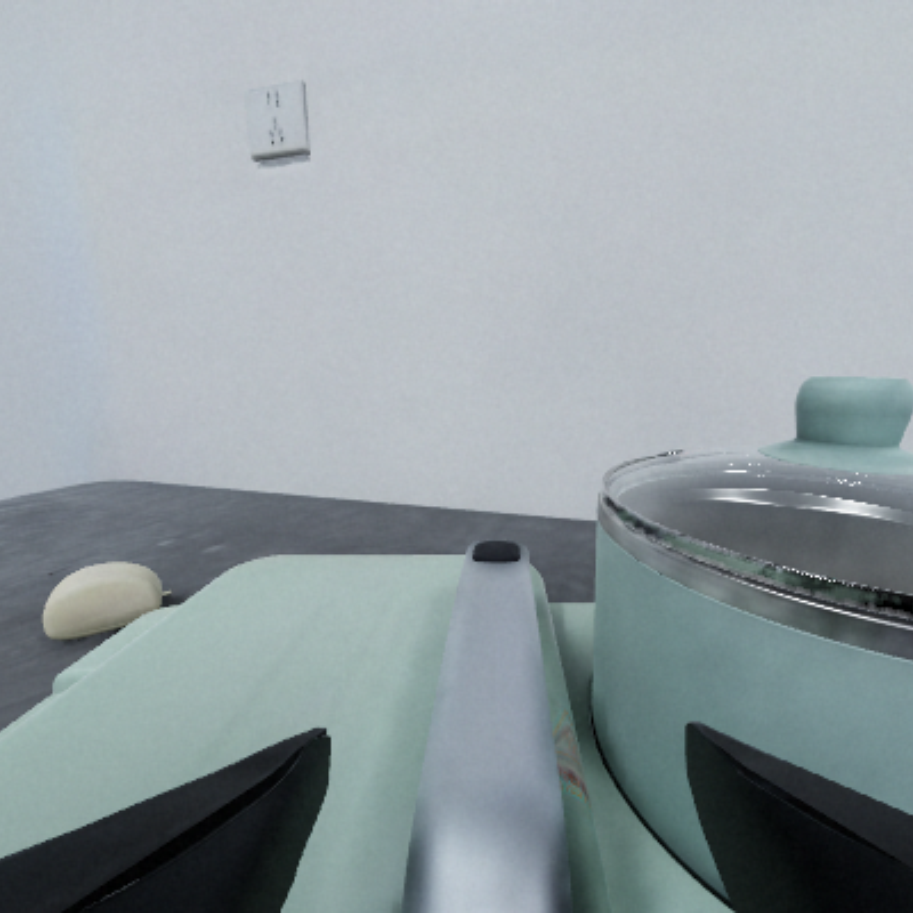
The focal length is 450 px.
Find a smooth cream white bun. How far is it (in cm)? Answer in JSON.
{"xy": [124, 590], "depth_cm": 31.8}
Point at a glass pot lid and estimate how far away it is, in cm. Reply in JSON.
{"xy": [781, 496], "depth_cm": 12.0}
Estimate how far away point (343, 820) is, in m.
0.099
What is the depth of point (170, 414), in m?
0.701
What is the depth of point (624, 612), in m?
0.136
